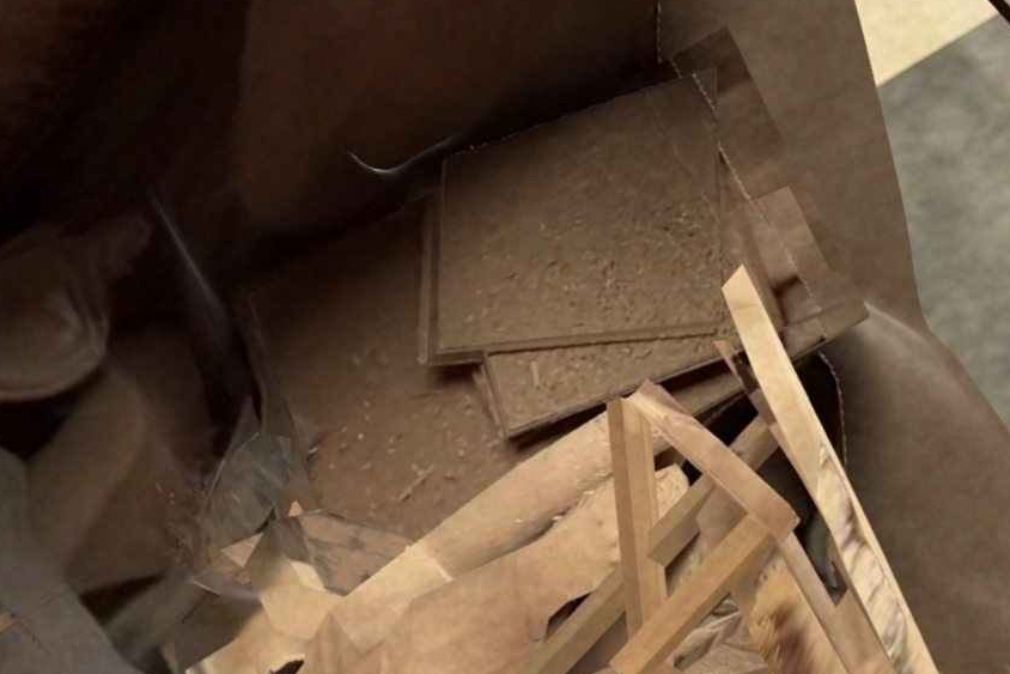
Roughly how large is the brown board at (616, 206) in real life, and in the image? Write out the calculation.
Physical span ≈ 23.2 cm
Endpoints: (440, 225), (720, 195)
Span in the image = √((720 - 440)² + (225 - 195)²) = 282 px
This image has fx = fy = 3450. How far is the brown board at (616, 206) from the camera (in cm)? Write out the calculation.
Distance from the camera = focal length · physical span / span in the image = 3450 · 23.2 / 282 = 283.8 cm
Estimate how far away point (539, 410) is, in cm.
277.1
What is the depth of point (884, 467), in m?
2.86
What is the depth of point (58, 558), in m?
2.60
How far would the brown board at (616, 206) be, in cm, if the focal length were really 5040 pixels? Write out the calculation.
Distance from the camera = focal length · physical span / span in the image = 5040 · 23.2 / 282 = 414.6 cm
